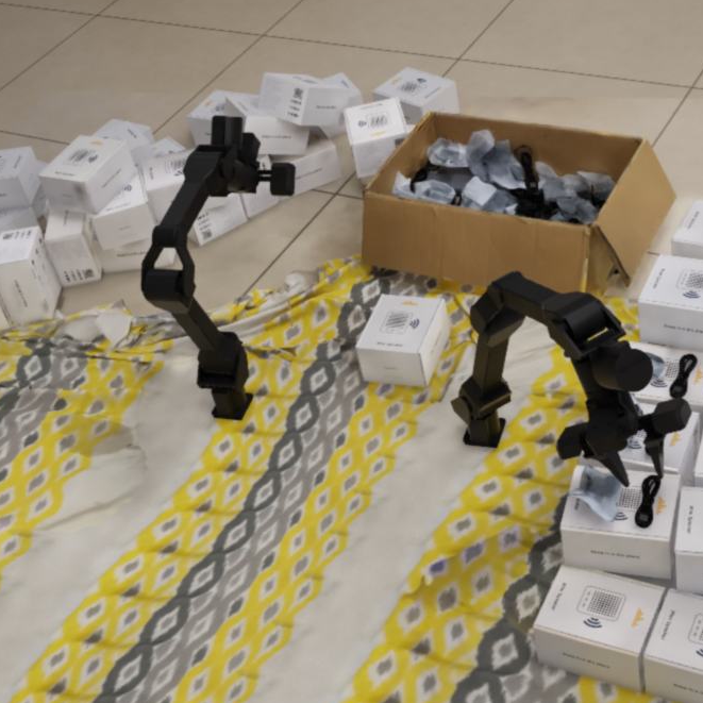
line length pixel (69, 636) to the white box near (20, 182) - 124 centimeters
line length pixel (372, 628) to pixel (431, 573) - 13 centimeters
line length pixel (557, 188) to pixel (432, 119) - 33 centimeters
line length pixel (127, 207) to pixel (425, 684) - 131 centimeters
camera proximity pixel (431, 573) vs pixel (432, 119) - pixel (431, 573)
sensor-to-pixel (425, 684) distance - 196 centimeters
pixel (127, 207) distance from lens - 281 centimeters
